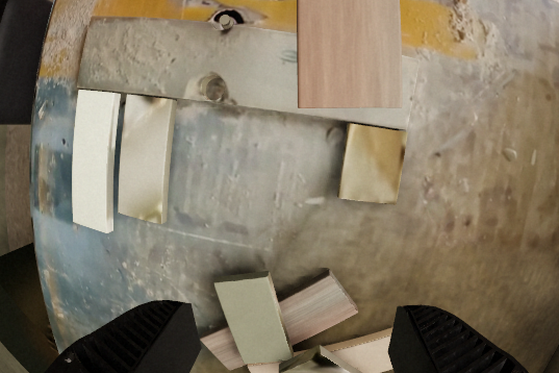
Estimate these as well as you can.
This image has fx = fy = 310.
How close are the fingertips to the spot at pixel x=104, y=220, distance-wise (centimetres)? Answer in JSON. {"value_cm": 23.2}
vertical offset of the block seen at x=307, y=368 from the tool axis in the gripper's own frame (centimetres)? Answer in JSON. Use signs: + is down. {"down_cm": 15.0}
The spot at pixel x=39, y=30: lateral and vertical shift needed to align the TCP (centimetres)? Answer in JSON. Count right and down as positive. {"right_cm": -35.4, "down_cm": -17.5}
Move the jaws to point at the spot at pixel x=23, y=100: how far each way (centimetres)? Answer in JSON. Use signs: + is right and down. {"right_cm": -37.7, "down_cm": -8.5}
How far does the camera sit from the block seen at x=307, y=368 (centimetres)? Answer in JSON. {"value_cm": 21.9}
